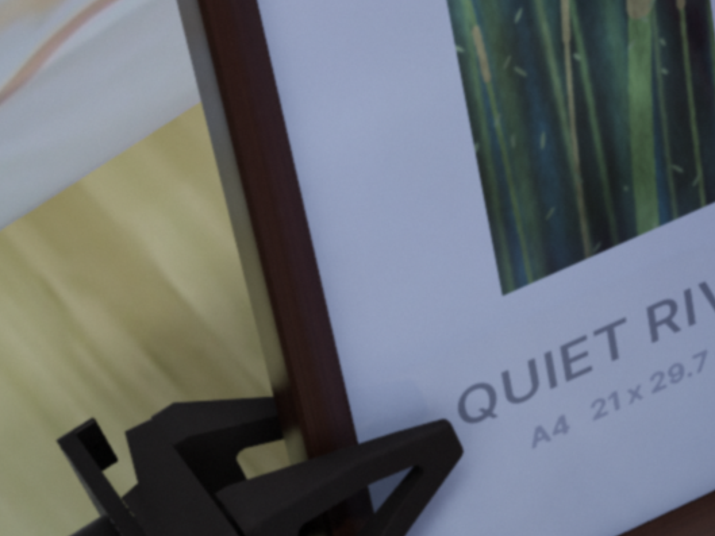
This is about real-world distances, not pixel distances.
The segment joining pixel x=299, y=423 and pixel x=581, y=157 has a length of 11.6 cm.
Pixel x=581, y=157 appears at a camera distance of 101.9 cm.
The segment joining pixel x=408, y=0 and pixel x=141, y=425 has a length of 16.4 cm.
